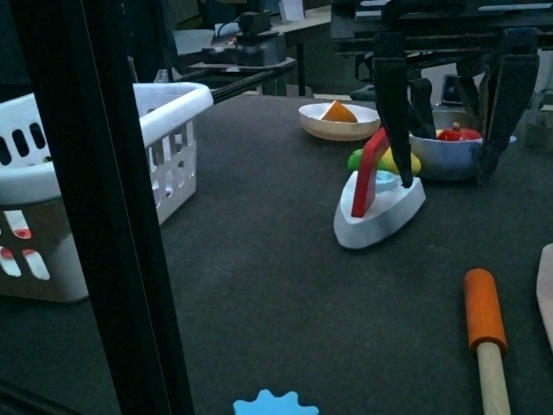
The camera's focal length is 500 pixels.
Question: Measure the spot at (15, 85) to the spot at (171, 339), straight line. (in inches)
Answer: The direct distance between the spot at (15, 85) and the spot at (171, 339) works out to 27.8 inches.

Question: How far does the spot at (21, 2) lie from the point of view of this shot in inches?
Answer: Seen from the camera, the spot at (21, 2) lies at a depth of 5.1 inches.

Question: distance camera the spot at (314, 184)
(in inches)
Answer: From the viewpoint of this photo, the spot at (314, 184) is 21.7 inches away.

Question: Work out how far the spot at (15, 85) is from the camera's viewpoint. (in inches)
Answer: Measured from the camera, the spot at (15, 85) is 29.5 inches away.

